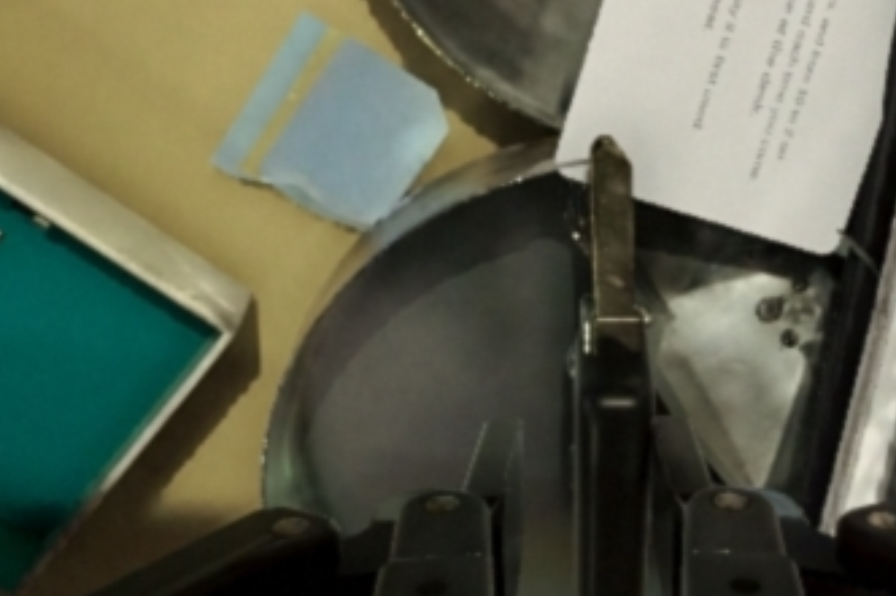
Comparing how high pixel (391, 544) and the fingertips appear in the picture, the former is lower.
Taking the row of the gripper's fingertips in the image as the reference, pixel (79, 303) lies above it.
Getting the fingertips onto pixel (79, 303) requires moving 9.4 centimeters to the left, 2.8 centimeters up and 1.2 centimeters forward.
